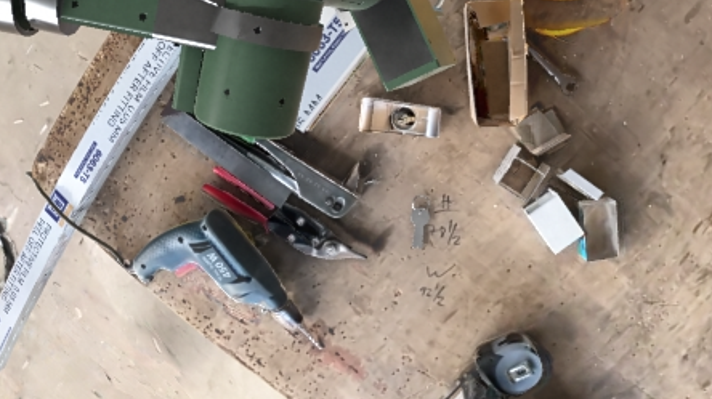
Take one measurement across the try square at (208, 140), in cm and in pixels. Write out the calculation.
Physical size ~ 20.4 cm
Opposite edges: (165, 104), (283, 202)
Apparent size = sqrt((283 - 165)**2 + (202 - 104)**2) = 153 px
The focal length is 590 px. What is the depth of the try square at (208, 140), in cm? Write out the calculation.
Depth = focal length * physical size / apparent size = 590 * 20.4 / 153 = 78.7 cm
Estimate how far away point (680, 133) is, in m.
0.719
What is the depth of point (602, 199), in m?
0.734
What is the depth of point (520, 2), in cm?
60.8
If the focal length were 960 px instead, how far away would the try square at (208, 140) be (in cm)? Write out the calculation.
Depth = focal length * physical size / apparent size = 960 * 20.4 / 153 = 128.0 cm
